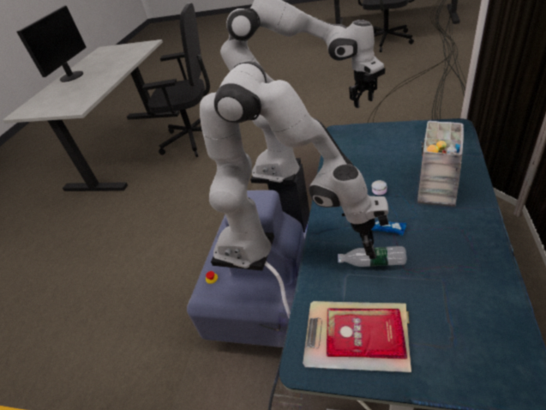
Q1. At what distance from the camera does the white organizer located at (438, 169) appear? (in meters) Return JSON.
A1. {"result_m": 1.43}

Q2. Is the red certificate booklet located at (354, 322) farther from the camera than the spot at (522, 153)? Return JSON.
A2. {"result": false}

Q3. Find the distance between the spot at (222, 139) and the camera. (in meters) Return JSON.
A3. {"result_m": 1.13}

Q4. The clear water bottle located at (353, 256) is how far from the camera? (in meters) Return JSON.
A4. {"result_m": 1.35}

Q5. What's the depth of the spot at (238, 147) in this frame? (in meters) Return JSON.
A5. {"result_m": 1.18}

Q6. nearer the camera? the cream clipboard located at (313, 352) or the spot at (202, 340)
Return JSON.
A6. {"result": "cream clipboard located at (313, 352)"}

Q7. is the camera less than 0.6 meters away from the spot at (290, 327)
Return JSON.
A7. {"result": false}

